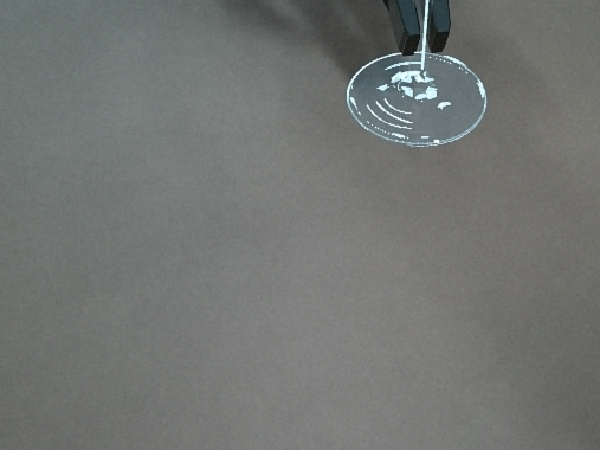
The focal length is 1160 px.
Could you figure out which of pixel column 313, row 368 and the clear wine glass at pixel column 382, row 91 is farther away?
My answer is the clear wine glass at pixel column 382, row 91.
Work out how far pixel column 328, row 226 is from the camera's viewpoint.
Looks like 53.5 centimetres.
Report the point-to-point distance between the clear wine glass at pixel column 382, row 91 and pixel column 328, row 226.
Best guess: 9.2 centimetres.
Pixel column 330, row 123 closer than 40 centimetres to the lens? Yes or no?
No.
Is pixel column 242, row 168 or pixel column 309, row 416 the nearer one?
Pixel column 309, row 416 sits closer.
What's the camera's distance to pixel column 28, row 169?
Its depth is about 56.4 centimetres.
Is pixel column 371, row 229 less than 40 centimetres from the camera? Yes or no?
No.
